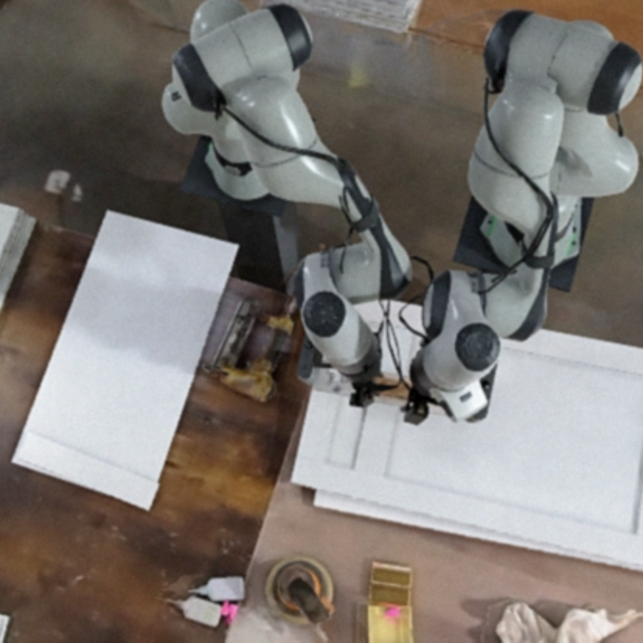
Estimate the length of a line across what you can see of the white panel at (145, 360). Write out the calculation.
Physical size ≈ 29.4 cm
Edge pixels: (60, 331), (193, 377)
Size in the image = √((193 − 60)² + (377 − 331)²) = 141 px
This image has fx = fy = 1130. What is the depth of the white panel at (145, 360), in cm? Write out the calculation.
Distance = focal length × physical size ÷ size in the image = 1130 × 29.4 ÷ 141 = 235.6 cm
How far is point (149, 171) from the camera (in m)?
3.382
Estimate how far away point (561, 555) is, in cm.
200.6
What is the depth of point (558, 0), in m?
2.959
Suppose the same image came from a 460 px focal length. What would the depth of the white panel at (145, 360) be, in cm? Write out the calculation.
Distance = focal length × physical size ÷ size in the image = 460 × 29.4 ÷ 141 = 95.9 cm
